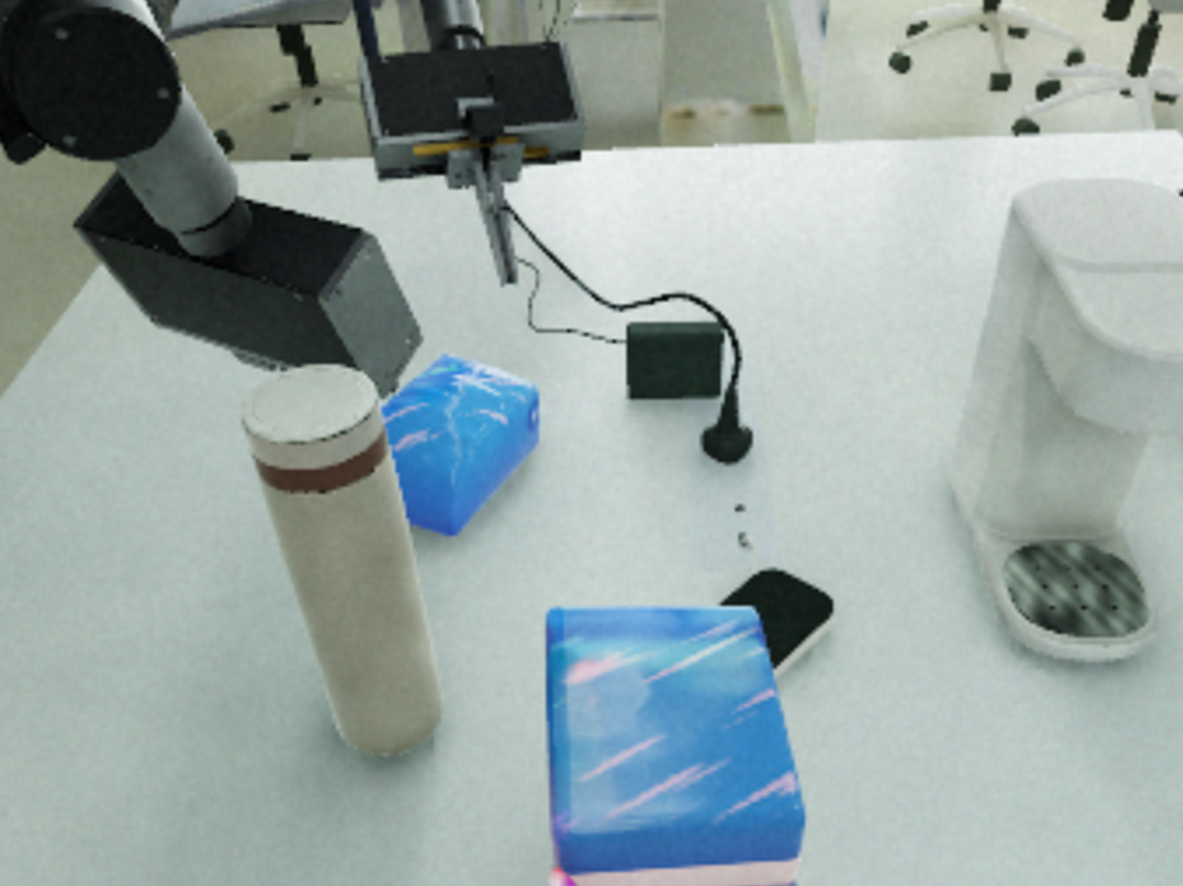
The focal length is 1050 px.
How wide is the cream cylinder at (337, 411), so I know how far to open the claw?
=> About 5.8 cm.
Between the cream water cup at (390, 632) and the power adapter at (680, 362), which is at greater depth?
=> The power adapter.
